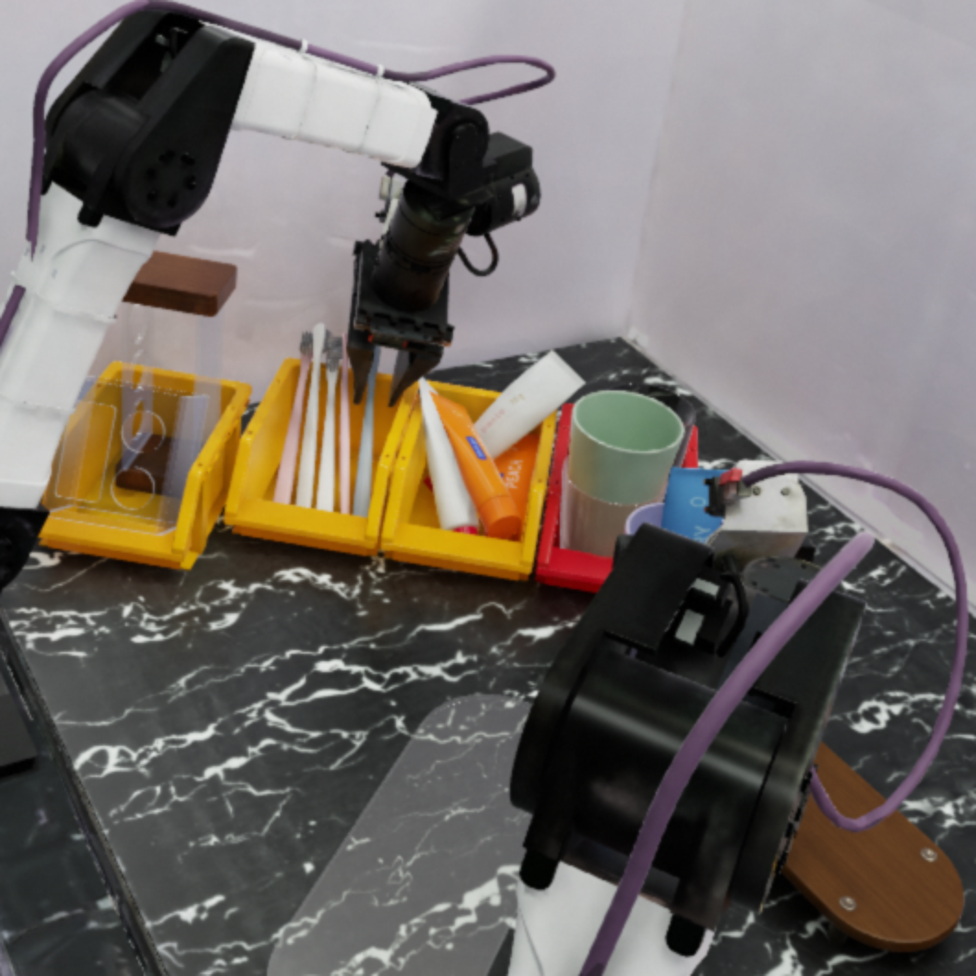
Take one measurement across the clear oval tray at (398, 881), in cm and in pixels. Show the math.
Real size ≈ 11.8 cm
Edges: (348, 832), (506, 935)
Size in pixels = √((506 - 348)² + (935 - 832)²) = 189 px
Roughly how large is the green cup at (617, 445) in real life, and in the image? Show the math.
Real size ≈ 8.1 cm
Edges: (571, 430), (671, 463)
Size in pixels = √((671 - 571)² + (463 - 430)²) = 105 px
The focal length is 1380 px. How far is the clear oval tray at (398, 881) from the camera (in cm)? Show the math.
Depth = focal length · real size / size in pixels = 1380 · 11.8 / 189 = 86.2 cm
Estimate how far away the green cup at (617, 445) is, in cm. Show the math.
Depth = focal length · real size / size in pixels = 1380 · 8.1 / 105 = 106.5 cm
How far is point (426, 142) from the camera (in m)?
0.982
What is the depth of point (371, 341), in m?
1.106
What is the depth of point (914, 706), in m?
1.042
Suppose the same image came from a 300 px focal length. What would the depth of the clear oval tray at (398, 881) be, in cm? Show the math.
Depth = focal length · real size / size in pixels = 300 · 11.8 / 189 = 18.7 cm
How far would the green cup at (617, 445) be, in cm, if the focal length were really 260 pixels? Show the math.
Depth = focal length · real size / size in pixels = 260 · 8.1 / 105 = 20.1 cm
